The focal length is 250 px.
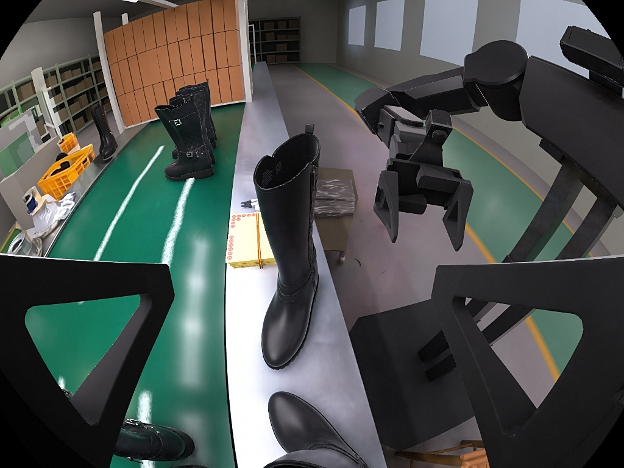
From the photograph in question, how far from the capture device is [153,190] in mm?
863

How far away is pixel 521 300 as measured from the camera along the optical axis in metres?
0.04

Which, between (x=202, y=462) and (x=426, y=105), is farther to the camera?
(x=426, y=105)

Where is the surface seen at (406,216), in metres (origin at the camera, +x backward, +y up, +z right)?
(-1.877, 0.139, 0.756)

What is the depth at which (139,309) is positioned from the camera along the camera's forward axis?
0.219ft

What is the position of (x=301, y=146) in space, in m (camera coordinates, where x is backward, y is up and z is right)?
(-0.348, 0.129, -0.015)

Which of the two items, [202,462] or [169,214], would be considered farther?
[169,214]

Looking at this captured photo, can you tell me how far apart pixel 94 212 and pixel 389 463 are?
169.7cm

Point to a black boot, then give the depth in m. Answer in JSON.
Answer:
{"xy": [290, 241], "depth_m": 0.307}

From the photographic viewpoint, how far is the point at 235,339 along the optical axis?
44.2cm

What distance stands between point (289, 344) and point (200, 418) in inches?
9.28

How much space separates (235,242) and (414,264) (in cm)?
129.8

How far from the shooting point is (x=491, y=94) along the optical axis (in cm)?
28.7

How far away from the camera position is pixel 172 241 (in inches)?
26.02

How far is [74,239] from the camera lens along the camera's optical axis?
659 mm

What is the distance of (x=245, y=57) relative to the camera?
142.7cm

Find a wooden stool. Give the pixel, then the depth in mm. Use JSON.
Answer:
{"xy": [467, 463], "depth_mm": 377}

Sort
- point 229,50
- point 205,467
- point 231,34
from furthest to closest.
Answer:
point 229,50, point 231,34, point 205,467

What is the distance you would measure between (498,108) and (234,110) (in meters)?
1.72
